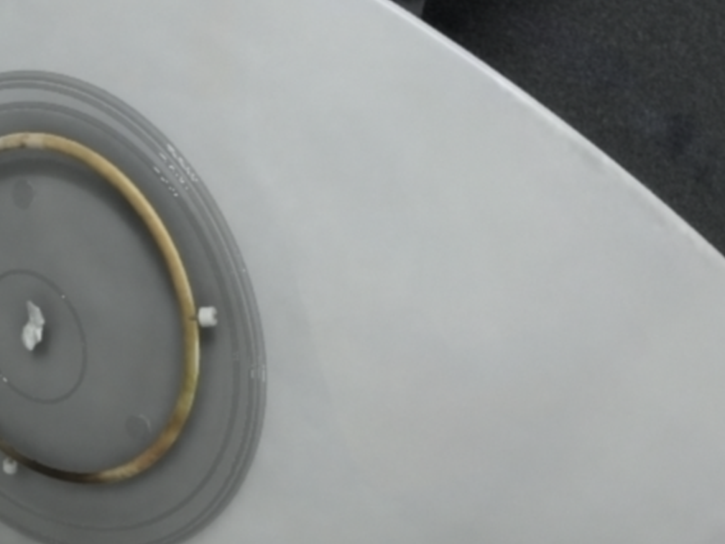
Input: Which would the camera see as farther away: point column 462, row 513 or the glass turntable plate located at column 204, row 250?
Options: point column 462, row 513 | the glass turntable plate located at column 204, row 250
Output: point column 462, row 513
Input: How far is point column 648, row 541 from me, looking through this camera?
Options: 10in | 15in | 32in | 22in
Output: 10in
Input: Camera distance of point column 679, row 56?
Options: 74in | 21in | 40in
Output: 40in
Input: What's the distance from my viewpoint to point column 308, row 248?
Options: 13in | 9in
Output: 9in
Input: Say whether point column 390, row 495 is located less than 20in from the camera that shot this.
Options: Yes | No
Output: Yes
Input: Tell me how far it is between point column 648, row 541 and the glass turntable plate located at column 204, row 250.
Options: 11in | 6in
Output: 11in
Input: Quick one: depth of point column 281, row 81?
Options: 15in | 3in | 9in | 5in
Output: 9in
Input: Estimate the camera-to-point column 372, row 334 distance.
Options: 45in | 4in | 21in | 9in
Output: 9in
